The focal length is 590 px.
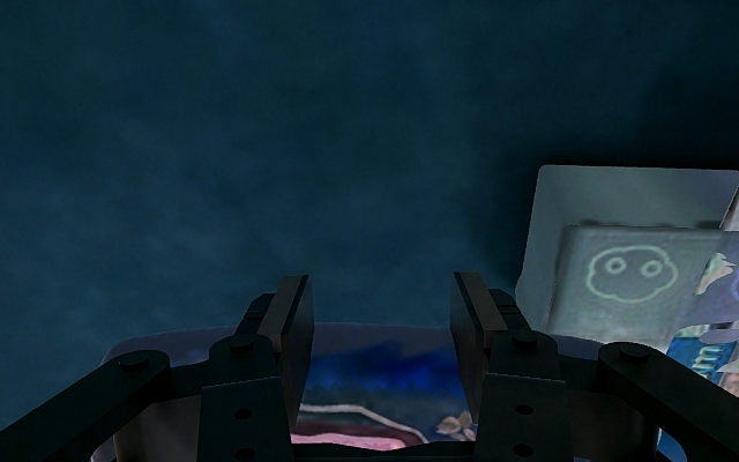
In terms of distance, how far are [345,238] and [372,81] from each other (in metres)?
0.078

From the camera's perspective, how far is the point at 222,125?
248mm

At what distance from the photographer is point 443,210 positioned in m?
0.269

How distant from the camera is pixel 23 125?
251mm

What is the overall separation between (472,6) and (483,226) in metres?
0.100

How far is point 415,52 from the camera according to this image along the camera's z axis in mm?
228

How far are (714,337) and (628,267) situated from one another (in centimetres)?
5.6

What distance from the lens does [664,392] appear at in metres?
0.094

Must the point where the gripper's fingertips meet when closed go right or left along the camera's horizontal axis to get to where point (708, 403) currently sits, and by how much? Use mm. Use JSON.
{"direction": "right", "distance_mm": 49}

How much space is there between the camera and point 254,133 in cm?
25.0

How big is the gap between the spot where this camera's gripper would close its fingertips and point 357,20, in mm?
124

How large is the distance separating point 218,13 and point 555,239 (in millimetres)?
155

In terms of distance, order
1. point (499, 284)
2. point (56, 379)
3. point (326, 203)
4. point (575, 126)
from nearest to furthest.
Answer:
point (575, 126) < point (326, 203) < point (499, 284) < point (56, 379)

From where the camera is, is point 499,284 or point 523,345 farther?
point 499,284

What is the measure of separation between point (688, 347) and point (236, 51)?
8.70 inches

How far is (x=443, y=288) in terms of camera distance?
0.295 m

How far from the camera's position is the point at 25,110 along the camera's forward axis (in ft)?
0.810

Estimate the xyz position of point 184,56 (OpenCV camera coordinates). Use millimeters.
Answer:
(-73, -69, 232)

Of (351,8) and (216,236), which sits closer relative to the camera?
(351,8)

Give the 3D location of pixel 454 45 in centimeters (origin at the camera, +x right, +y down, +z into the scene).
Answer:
(3.3, -7.2, 22.6)

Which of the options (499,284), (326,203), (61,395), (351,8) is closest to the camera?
(61,395)

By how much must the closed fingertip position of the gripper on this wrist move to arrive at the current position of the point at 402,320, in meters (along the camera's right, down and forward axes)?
(0.014, 0.025, 0.156)

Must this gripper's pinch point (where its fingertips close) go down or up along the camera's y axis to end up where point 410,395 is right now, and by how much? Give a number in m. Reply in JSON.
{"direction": "down", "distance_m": 0.018}

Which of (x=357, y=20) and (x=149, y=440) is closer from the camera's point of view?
(x=149, y=440)

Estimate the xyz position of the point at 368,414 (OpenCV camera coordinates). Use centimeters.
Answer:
(0.0, 4.6, 14.7)

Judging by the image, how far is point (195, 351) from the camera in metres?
0.159

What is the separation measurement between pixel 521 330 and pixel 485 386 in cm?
2.8
